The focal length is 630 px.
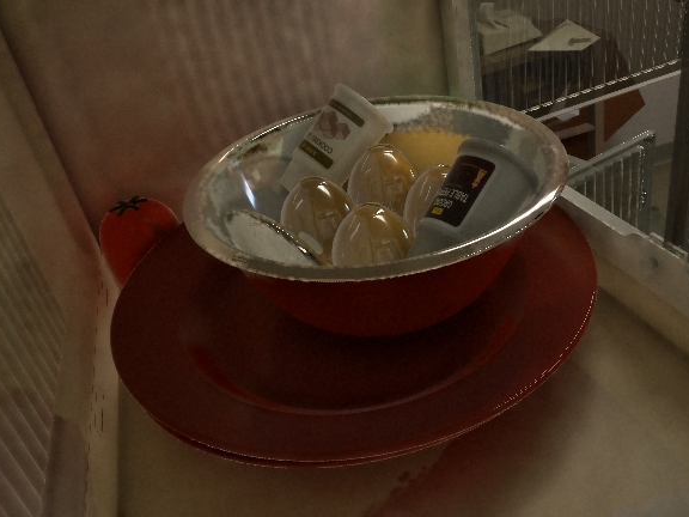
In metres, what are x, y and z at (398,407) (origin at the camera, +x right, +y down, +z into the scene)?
(0.024, 0.065, 0.276)

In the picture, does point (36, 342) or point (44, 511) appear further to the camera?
point (36, 342)

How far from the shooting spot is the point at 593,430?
0.908ft

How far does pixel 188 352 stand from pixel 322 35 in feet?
0.767

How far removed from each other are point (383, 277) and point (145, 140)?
9.68 inches

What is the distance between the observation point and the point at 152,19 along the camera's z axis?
396 millimetres

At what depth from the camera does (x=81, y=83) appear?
0.401 m

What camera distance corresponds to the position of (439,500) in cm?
26.3

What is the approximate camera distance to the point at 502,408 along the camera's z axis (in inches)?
9.97

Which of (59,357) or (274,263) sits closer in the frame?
(274,263)

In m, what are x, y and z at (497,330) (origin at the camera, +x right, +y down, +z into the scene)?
(0.079, 0.037, 0.325)

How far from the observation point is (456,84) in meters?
0.454

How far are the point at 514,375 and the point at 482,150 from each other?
0.106 metres

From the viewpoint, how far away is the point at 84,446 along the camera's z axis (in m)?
0.279

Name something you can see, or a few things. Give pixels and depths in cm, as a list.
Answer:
- toy tomato (126, 237): 39.6 cm

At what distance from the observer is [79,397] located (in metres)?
0.300

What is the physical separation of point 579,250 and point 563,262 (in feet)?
0.035

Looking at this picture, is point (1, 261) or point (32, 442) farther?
point (1, 261)
